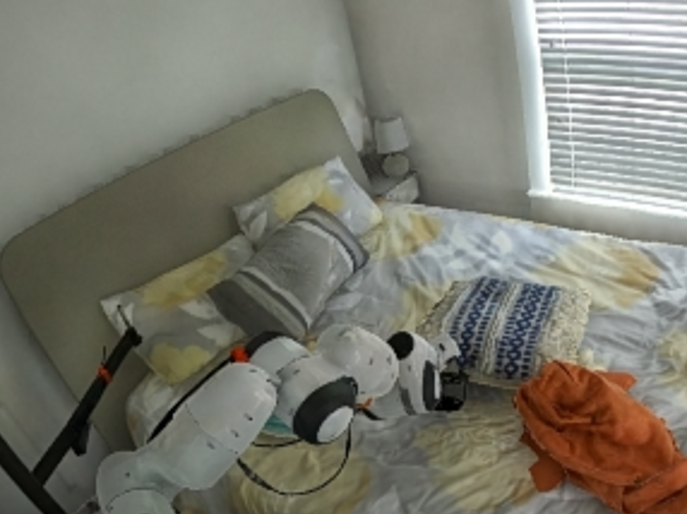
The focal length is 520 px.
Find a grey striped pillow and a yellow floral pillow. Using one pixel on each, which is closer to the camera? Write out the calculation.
Grey striped pillow: pixel (258, 294), depth ≈ 166.1 cm
Yellow floral pillow: pixel (325, 186), depth ≈ 213.6 cm
Compare the depths: 166.1 < 213.6
Answer: grey striped pillow
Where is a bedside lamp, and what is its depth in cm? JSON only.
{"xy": [387, 133], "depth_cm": 264.4}
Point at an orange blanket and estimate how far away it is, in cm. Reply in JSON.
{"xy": [587, 421], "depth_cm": 109.2}
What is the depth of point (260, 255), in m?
1.780
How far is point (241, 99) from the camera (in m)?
2.154
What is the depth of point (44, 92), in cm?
145.5
